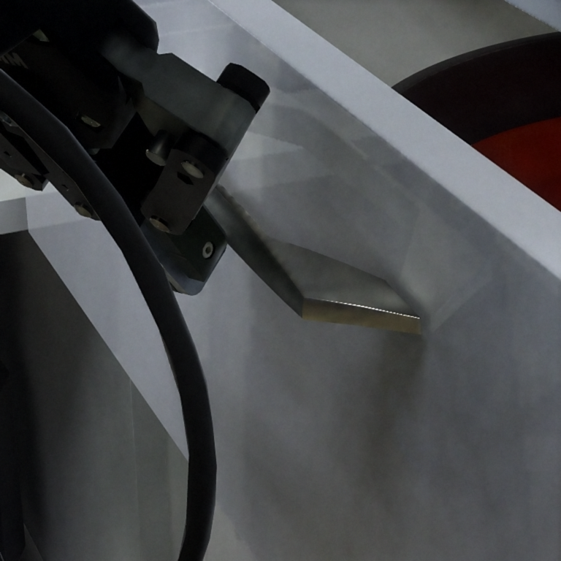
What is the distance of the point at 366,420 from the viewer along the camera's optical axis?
50.7cm

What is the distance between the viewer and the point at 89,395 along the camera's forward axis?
3.462ft

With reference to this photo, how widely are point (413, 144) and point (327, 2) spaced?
39.4 cm

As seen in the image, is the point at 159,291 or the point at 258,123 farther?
the point at 258,123

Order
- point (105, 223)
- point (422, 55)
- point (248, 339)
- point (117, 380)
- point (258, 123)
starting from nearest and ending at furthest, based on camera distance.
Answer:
point (105, 223)
point (258, 123)
point (248, 339)
point (422, 55)
point (117, 380)

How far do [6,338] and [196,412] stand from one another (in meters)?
0.935

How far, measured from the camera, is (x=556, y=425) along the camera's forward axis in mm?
400

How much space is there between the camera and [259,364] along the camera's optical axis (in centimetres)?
58.5

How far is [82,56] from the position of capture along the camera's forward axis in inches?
15.45

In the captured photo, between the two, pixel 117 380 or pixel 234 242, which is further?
pixel 117 380

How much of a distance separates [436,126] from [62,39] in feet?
0.386

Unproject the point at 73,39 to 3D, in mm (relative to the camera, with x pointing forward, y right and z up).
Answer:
(390, -45, 52)

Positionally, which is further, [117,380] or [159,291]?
[117,380]

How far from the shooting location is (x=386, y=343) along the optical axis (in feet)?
1.585

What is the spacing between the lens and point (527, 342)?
1.332 ft

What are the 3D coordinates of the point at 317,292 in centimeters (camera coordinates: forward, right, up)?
(46.1, 0.9, -0.3)

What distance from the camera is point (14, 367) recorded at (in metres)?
1.248

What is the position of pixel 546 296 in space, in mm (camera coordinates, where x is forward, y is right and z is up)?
(394, 58, -4)

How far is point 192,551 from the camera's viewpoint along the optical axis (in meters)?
0.354

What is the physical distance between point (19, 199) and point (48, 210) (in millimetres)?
71

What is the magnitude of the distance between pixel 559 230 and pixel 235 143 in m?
0.076

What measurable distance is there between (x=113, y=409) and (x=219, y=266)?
1.361 feet

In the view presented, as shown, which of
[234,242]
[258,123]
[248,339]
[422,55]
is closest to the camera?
[234,242]
